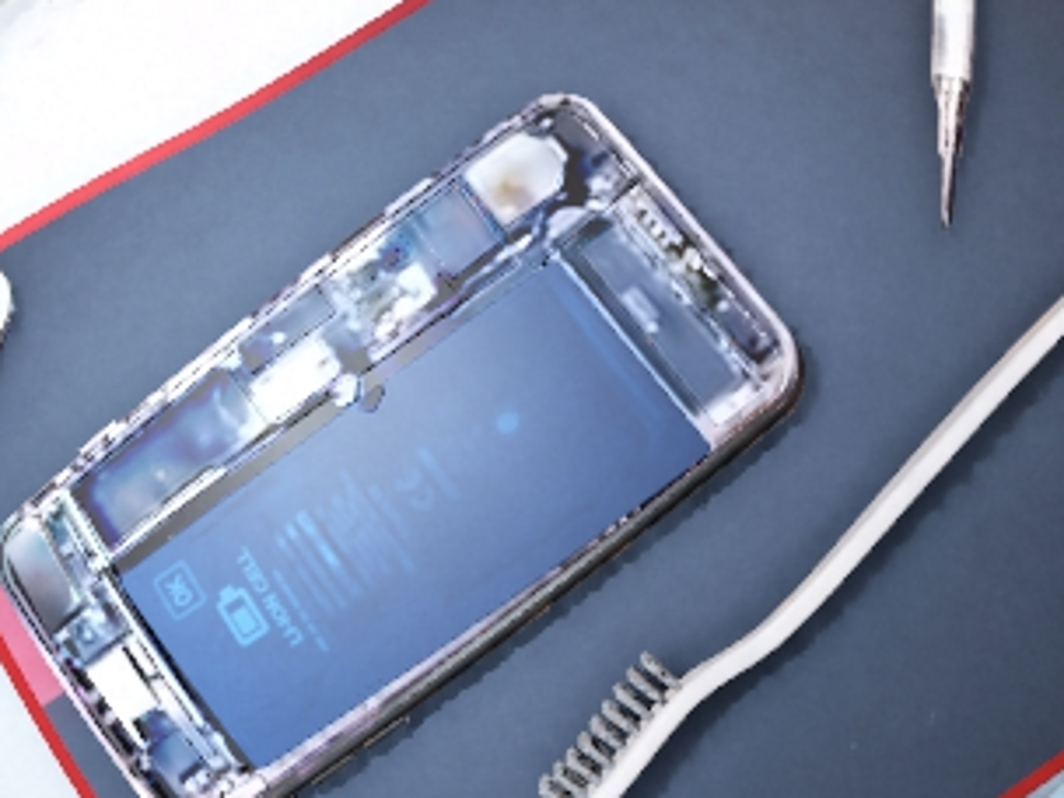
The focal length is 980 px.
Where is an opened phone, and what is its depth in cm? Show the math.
Location: (337, 512)
Opposite edges: (262, 306), (517, 630)
Apparent size = √((517 - 262)² + (630 - 306)²) = 412 px
True size ≈ 7.8 cm
Depth = focal length × true size / apparent size = 980 × 7.8 / 412 = 18.6 cm
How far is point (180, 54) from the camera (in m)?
0.202
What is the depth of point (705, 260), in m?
0.185
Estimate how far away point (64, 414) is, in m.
0.185
